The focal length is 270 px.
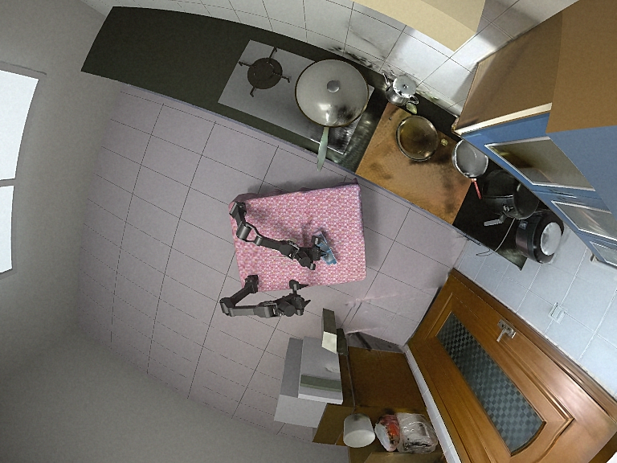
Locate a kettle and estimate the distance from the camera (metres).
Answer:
(395, 90), 1.111 metres

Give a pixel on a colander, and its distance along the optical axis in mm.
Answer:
(422, 135), 1265 mm

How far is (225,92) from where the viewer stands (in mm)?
1269

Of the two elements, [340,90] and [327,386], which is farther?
[327,386]

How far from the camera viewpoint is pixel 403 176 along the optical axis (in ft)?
4.325

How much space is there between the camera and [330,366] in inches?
80.34

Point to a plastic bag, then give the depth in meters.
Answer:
(411, 424), 1.502 meters

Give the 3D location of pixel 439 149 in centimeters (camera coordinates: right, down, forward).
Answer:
(69.4, -43.5, 127.8)

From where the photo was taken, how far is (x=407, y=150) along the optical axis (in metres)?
1.284

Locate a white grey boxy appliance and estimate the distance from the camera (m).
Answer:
[321, 385], 1.750 m

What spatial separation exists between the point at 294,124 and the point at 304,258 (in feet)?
2.223

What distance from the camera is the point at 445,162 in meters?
1.291

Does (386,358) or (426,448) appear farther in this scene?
(386,358)

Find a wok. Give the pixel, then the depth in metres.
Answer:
(322, 88), 1.065 metres

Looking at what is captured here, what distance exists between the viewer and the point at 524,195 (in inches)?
40.49

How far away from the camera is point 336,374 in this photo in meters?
1.937

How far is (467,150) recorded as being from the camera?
49.83 inches

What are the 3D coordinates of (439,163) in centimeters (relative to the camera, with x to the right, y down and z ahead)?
(69.0, -35.9, 129.4)

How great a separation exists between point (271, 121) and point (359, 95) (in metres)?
0.468

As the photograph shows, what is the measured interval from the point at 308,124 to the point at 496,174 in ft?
3.403

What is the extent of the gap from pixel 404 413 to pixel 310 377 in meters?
0.784

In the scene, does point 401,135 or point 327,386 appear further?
point 327,386
